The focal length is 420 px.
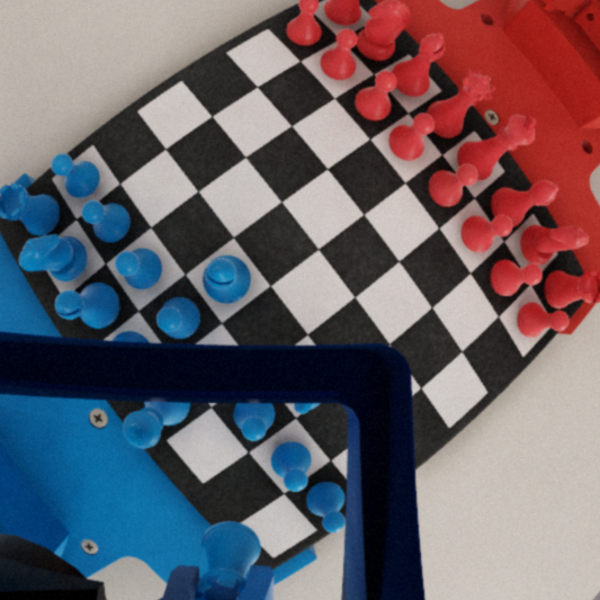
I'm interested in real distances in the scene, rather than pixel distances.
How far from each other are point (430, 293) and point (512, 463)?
10.1 cm

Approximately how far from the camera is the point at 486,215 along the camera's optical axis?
0.156 meters

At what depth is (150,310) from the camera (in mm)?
142

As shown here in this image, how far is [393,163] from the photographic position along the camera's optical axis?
15.2 cm

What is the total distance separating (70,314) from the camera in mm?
111

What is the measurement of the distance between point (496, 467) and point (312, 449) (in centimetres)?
9.8

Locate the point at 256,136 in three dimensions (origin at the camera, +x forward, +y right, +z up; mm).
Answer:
(147, -16, 61)

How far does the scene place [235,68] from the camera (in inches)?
5.78

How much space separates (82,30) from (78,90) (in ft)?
0.123

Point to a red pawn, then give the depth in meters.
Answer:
(332, 65), 0.144 meters

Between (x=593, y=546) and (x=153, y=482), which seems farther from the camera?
(x=593, y=546)

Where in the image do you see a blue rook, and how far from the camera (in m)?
[227,567], 0.084 m

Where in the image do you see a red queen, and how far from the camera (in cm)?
(444,115), 14.5 cm

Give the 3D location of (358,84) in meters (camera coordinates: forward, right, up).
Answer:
(0.152, 0.025, 0.086)

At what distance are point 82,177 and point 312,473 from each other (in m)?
0.137

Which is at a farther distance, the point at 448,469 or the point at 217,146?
the point at 448,469

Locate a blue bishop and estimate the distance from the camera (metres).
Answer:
(101, 301), 0.131 metres

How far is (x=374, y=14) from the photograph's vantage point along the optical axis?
13.0 cm

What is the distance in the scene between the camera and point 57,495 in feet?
0.461

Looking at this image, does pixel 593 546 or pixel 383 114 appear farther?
pixel 593 546

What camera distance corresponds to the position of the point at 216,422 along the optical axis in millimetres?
144
